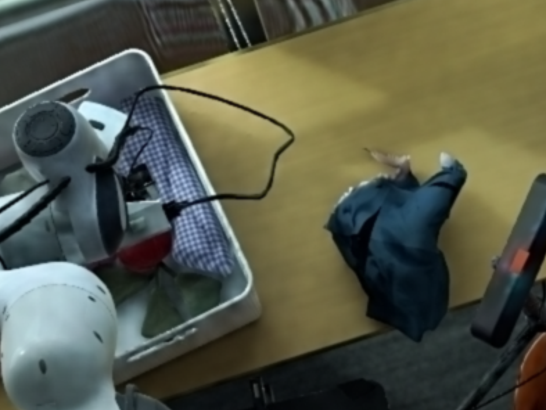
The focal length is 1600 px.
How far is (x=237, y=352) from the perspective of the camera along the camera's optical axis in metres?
2.184

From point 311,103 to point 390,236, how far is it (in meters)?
0.286

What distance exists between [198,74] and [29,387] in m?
0.930

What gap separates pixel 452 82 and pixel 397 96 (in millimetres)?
81

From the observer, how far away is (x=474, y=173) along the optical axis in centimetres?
221.4

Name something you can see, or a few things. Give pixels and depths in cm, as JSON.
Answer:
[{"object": "dark blue cloth", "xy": [412, 297], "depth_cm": 207.4}]

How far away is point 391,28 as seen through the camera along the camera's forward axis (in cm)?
229.0

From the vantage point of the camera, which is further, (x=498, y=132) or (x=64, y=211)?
(x=498, y=132)

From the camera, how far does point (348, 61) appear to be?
228.3 cm

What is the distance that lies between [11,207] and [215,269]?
1.522 feet

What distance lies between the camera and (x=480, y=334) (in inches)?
62.85

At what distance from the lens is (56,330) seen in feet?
4.806

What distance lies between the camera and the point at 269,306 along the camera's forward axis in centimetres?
219.6

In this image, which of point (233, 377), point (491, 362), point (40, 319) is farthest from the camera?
point (491, 362)

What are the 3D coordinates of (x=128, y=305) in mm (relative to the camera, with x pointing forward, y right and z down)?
(2217, -200, 139)

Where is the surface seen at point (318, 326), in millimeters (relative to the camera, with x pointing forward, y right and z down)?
(2180, 61, 165)

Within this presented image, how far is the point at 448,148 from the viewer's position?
2229mm

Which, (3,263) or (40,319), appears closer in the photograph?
(40,319)
